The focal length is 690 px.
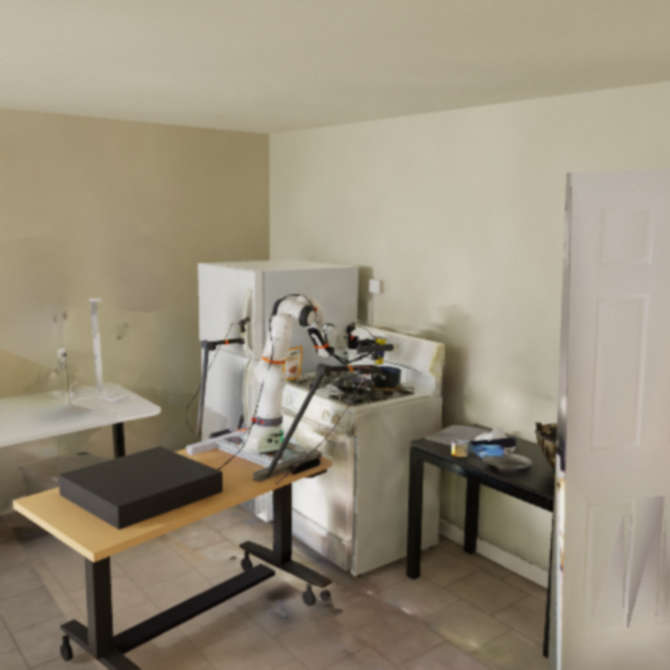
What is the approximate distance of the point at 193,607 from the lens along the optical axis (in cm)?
310.8

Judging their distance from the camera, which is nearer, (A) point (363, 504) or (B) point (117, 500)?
(B) point (117, 500)

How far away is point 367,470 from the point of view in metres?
3.52

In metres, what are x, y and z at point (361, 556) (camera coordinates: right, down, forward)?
(0.139, 1.151, 3.593)

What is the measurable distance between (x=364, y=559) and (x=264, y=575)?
539mm

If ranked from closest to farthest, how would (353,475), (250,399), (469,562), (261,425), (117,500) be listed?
(117,500), (261,425), (353,475), (469,562), (250,399)

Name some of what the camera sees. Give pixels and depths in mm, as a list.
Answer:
- thin white pole (93, 305): 4139 mm
- lid (503, 465): 3132 mm

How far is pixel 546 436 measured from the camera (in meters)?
3.10

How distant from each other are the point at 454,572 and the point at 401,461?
0.66 meters

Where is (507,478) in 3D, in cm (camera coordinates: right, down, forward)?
(75.6, 63.0, 304.2)

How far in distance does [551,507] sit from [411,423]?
37.73 inches

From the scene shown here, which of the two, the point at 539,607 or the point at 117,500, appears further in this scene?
the point at 539,607

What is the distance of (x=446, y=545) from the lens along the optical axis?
3.98 m

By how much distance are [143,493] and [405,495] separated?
1587 millimetres

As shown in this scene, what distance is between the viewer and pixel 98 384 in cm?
423.0

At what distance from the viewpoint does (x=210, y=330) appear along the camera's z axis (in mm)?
4357

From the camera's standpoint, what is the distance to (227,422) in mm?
4296

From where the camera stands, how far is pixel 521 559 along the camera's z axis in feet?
11.97
